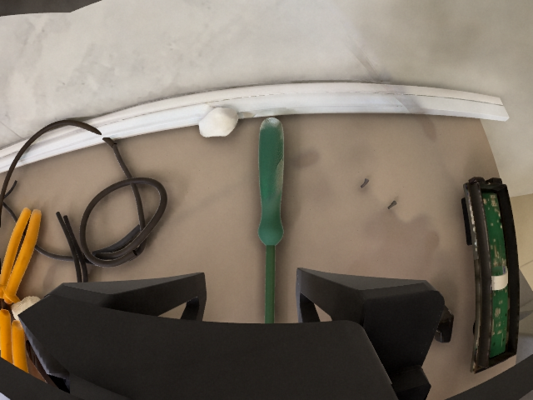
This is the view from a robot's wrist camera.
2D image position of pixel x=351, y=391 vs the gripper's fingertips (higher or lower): lower
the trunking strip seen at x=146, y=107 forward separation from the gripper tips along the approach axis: 13.8cm
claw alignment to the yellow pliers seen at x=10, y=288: left 27.5cm, down 6.7cm
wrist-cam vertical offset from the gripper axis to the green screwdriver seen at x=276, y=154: up 6.0cm
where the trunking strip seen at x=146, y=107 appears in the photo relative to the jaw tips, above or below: above
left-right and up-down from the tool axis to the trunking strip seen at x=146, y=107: left 11.5cm, up 11.2cm
